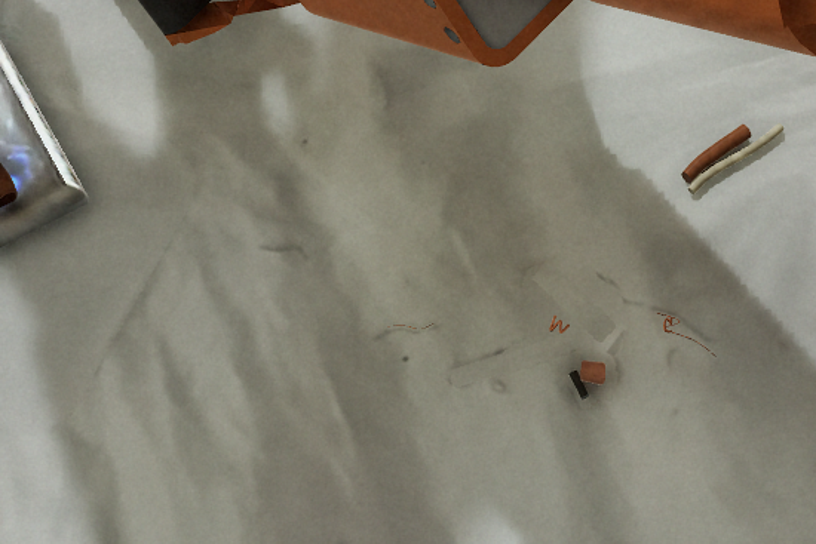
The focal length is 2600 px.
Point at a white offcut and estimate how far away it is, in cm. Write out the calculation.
Pixel: (695, 186)
Endpoints: (688, 189), (783, 126)
Size in pixels = √((783 − 688)² + (189 − 126)²) = 114 px
Real size ≈ 3.4 cm
Distance from the camera = focal length × real size ÷ size in pixels = 2600 × 3.4 ÷ 114 = 77.5 cm
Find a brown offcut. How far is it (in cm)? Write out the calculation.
Pixel: (718, 148)
Endpoints: (682, 178), (748, 127)
Size in pixels = √((748 − 682)² + (178 − 127)²) = 83 px
Real size ≈ 2.4 cm
Distance from the camera = focal length × real size ÷ size in pixels = 2600 × 2.4 ÷ 83 = 75.2 cm
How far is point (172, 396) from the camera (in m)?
0.73
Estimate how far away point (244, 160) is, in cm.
75.4
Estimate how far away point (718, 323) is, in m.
0.73
